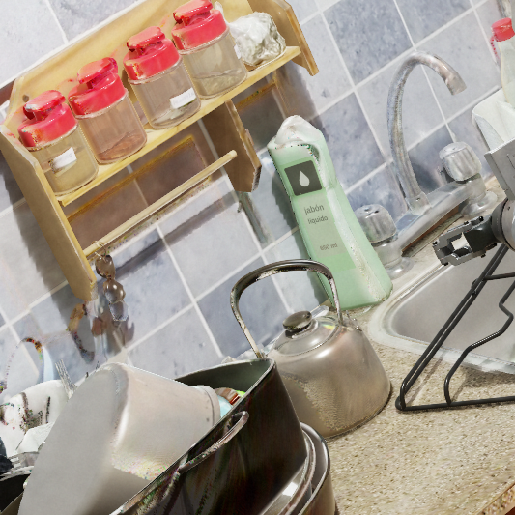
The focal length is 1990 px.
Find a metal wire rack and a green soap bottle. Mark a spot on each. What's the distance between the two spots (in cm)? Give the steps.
Metal wire rack: at (503, 248), depth ≈ 249.5 cm
Green soap bottle: at (360, 262), depth ≈ 247.7 cm
Offset in the image plane ≈ 18.0 cm
Depth offset = 249.5 - 247.7 = 1.8 cm
Straight-line distance = sqrt(offset in the image plane^2 + depth offset^2) = sqrt(18.0^2 + 1.8^2) = 18.1 cm
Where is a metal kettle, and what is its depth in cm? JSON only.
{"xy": [329, 403], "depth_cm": 222.4}
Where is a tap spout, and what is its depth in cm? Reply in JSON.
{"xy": [404, 166], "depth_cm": 257.5}
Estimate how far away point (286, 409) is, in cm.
202.4
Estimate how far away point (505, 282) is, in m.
2.584
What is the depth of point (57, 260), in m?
2.337
